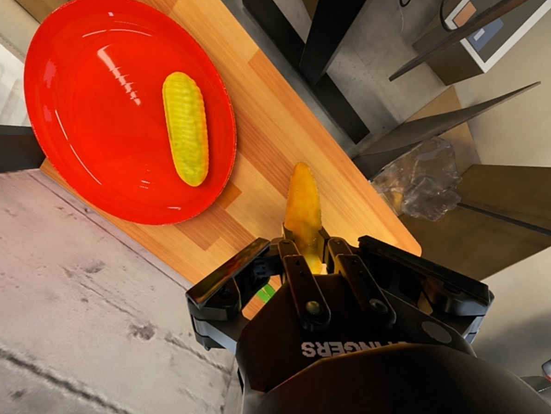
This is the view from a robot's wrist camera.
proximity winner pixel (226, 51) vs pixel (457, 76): pixel (226, 51)
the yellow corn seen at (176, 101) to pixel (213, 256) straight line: 16.7 centimetres
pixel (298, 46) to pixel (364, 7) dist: 36.3 centimetres
